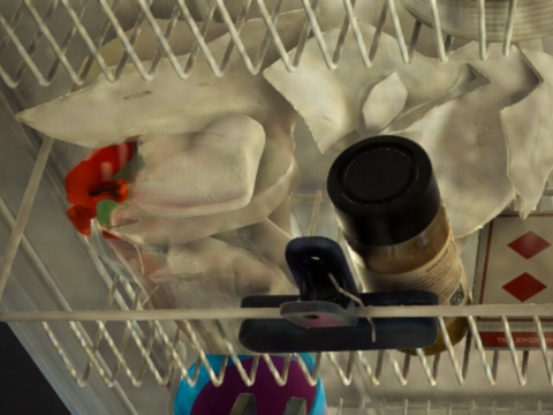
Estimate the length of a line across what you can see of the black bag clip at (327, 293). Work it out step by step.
Actual size ≈ 7.7 cm
Endpoints: (249, 296), (429, 291)
Size in pixels = √((429 − 249)² + (296 − 291)²) = 180 px
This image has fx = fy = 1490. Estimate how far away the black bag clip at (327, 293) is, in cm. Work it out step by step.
Depth = focal length × actual size / size in pixels = 1490 × 7.7 / 180 = 63.7 cm
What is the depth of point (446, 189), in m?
0.652
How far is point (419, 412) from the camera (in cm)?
90.3
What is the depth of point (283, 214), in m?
0.678
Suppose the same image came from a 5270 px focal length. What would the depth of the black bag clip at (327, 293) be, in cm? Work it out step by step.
Depth = focal length × actual size / size in pixels = 5270 × 7.7 / 180 = 225.4 cm
